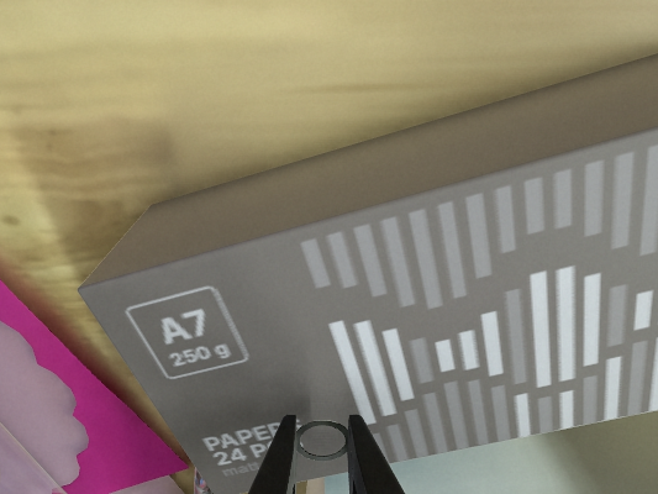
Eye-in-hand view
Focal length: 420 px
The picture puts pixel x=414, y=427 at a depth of 13.3 centimetres.
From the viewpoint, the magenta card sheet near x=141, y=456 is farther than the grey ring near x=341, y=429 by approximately 10.3 centimetres.
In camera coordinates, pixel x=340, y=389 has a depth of 12.4 centimetres.
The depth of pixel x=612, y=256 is 10.7 centimetres.
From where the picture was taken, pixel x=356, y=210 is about 9.8 centimetres away.
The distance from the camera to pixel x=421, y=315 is 11.3 centimetres.
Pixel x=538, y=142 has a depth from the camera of 10.3 centimetres.
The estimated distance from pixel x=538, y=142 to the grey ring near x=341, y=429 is 8.8 centimetres.
